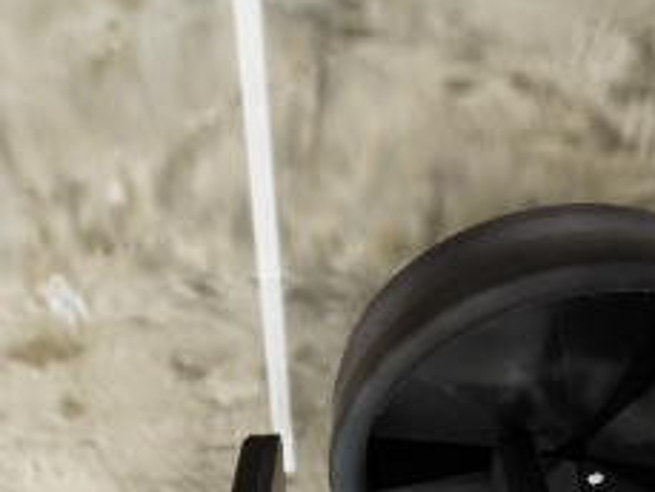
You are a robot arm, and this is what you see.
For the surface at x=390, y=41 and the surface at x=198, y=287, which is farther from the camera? the surface at x=198, y=287
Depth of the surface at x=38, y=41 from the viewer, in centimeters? 8.9cm
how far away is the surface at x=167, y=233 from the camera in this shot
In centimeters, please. 10.4cm
